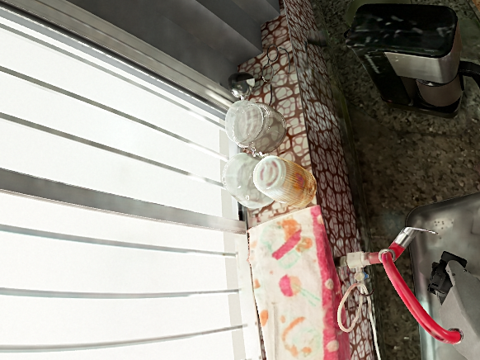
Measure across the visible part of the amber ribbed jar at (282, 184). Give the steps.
Physical size ≈ 8.1 cm
Endpoints: (275, 200), (294, 162)
Size in the image = √((294 - 275)² + (200 - 162)²) = 42 px
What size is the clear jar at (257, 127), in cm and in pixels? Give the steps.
Physical size ≈ 14.2 cm
Endpoints: (229, 108), (281, 144)
Size in the image = √((281 - 229)² + (144 - 108)²) = 63 px
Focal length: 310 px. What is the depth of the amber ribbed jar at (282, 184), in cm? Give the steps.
Distance = focal length · physical size / size in the image = 310 · 8.1 / 42 = 59.8 cm
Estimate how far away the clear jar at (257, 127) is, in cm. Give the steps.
Distance = focal length · physical size / size in the image = 310 · 14.2 / 63 = 69.9 cm
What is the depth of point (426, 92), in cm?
72.0
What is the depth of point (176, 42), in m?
0.642
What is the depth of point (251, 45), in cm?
77.1
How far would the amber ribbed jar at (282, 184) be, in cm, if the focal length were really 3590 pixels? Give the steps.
Distance = focal length · physical size / size in the image = 3590 · 8.1 / 42 = 692.4 cm
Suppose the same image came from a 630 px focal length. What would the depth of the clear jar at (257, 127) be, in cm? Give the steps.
Distance = focal length · physical size / size in the image = 630 · 14.2 / 63 = 142.0 cm
